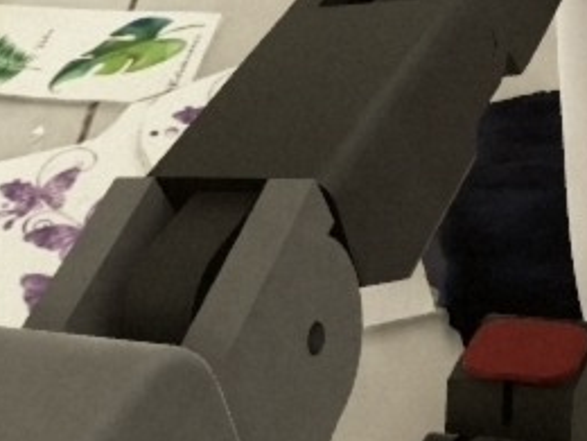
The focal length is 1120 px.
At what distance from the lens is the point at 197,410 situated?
0.498ft

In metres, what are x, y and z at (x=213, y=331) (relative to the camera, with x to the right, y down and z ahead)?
(-0.012, 0.016, 0.166)

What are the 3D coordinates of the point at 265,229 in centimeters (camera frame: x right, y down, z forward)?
(-0.5, 0.1, 17.8)

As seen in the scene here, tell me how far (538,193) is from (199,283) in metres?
0.353

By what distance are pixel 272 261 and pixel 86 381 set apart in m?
0.041

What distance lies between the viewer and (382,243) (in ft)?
0.676

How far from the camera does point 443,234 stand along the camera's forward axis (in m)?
0.510

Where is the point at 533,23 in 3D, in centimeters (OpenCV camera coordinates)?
(5.8, -4.7, 28.0)

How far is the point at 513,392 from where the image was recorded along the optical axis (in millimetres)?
333

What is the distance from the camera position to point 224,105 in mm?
221

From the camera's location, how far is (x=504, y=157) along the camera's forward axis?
21.04 inches

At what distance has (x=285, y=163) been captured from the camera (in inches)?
7.66

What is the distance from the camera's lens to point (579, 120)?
1.103 feet

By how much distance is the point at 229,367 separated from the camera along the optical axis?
0.532 feet
